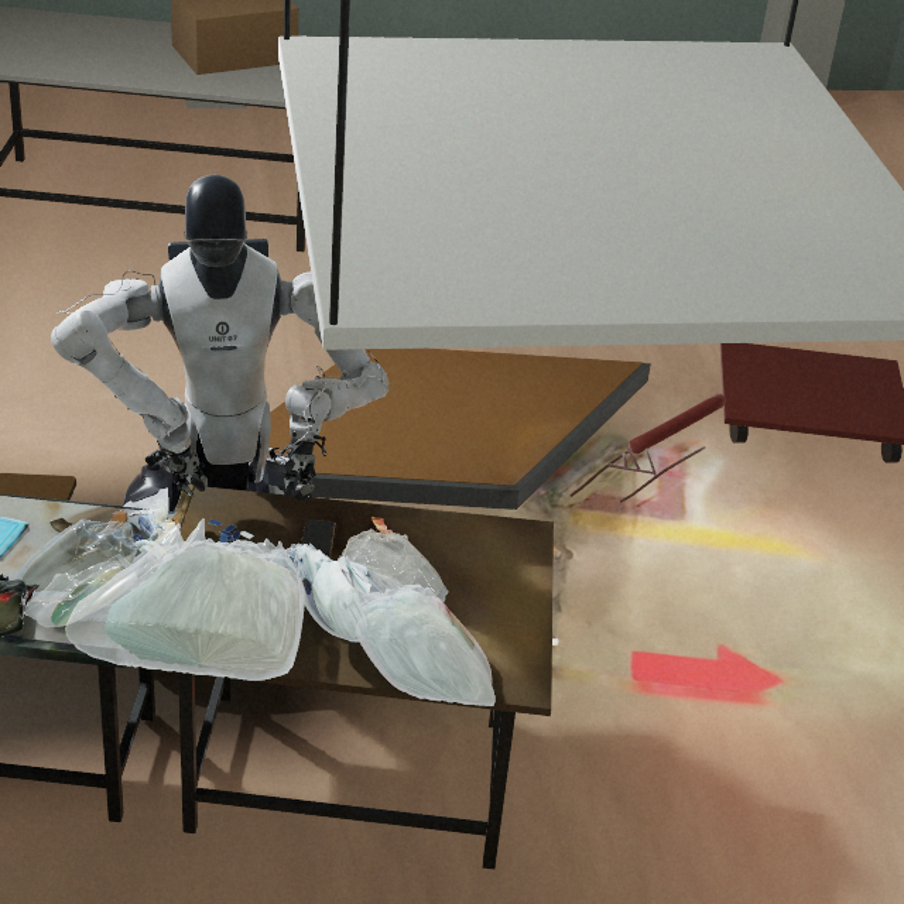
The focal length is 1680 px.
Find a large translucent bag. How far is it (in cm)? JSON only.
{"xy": [228, 585], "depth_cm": 411.4}
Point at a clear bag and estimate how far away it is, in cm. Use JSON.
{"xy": [88, 545], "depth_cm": 429.3}
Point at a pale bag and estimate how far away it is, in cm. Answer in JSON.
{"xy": [399, 629], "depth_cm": 411.2}
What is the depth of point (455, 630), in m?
4.18
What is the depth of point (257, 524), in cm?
460.6
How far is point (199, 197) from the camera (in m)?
4.21
